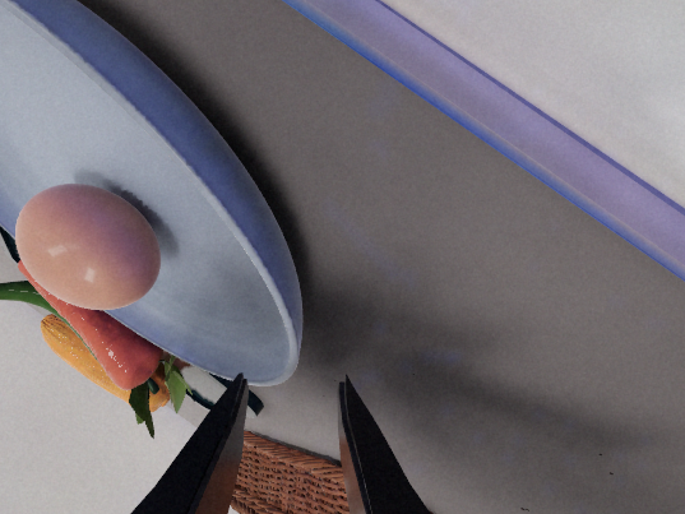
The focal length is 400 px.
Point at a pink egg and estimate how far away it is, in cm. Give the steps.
Location: (81, 267)
Endpoints: (20, 213), (155, 280)
Size in the image = √((155 - 20)² + (280 - 213)²) = 151 px
Actual size ≈ 5.3 cm
Depth = focal length × actual size / size in the image = 400 × 5.3 / 151 = 14.0 cm
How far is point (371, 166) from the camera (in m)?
0.10
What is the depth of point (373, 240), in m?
0.12
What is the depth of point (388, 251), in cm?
11.5
